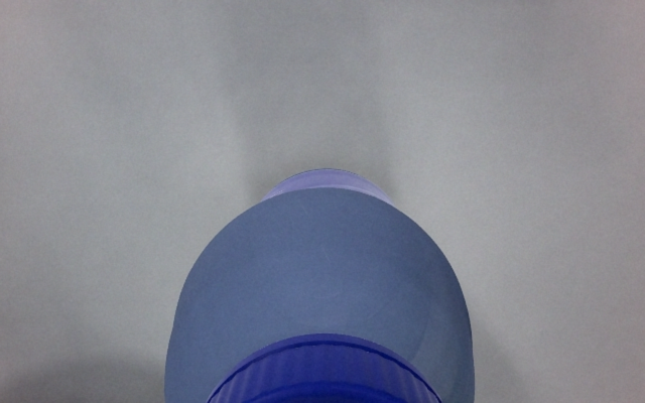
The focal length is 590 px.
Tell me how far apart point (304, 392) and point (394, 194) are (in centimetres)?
22.7

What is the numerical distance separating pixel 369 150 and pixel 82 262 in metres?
0.155

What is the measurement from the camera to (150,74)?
0.942ft

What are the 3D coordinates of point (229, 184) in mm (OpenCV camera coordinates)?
(-46, -8, 293)

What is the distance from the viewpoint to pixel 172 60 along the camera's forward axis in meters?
0.286

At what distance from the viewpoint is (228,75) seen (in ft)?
0.942

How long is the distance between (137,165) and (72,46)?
0.065 meters

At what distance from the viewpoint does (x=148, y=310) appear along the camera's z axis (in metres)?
0.299

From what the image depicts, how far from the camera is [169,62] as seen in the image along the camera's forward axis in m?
0.287

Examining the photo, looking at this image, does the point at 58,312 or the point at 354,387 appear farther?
the point at 58,312

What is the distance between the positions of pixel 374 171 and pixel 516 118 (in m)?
0.075

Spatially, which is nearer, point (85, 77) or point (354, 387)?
point (354, 387)

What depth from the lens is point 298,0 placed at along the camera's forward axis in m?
0.284

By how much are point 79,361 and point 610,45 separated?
309 millimetres

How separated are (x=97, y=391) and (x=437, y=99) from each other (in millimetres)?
229

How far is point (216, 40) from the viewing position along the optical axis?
28.6cm

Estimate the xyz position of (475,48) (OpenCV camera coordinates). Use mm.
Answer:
(74, -74, 286)

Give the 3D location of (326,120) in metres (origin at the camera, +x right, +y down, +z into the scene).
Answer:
(0.002, -0.040, 0.290)

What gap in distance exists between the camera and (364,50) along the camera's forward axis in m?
0.286

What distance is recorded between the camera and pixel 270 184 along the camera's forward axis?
0.293 m

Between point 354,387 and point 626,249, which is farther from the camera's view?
point 626,249
